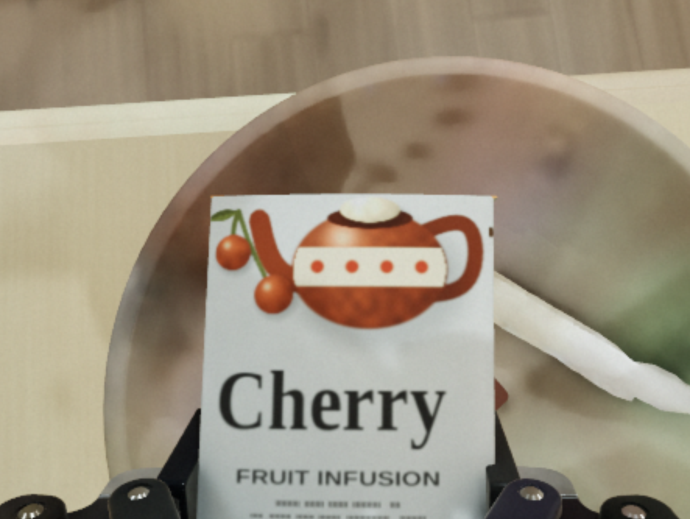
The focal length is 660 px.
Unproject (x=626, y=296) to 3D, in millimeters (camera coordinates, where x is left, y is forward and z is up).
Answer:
(-146, 331, -19)

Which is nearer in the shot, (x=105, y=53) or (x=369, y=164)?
(x=369, y=164)

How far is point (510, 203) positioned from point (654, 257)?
78 mm

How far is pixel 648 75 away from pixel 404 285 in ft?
1.11

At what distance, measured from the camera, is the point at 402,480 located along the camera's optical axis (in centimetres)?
14.4

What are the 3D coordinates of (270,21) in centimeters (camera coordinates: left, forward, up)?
(13.8, 125.8, 44.5)

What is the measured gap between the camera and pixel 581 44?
1.23 metres

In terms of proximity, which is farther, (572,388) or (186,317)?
(572,388)

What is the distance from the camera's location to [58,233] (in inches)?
15.91

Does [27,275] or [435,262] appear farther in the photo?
[27,275]

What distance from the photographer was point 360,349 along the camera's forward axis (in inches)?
5.90

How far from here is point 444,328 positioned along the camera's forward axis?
0.15 metres

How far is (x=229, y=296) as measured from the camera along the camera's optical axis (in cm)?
15.6

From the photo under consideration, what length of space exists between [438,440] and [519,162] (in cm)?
21.4

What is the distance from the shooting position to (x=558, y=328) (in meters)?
0.34

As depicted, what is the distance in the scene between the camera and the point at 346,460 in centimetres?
14.6

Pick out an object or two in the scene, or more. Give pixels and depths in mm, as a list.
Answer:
- white curved strip (648, 385): 312 mm

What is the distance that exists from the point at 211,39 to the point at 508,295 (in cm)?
105.7
